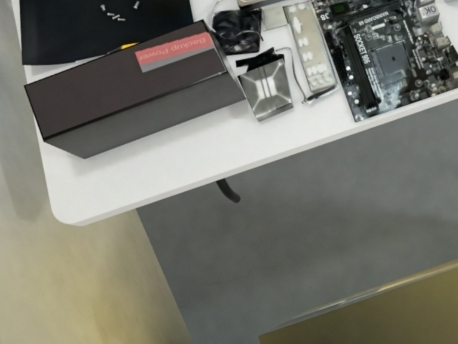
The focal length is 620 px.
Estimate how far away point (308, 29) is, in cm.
99.2
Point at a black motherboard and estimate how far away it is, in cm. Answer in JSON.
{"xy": [385, 46], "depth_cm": 96.4}
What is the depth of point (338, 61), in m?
0.961
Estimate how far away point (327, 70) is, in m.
0.969
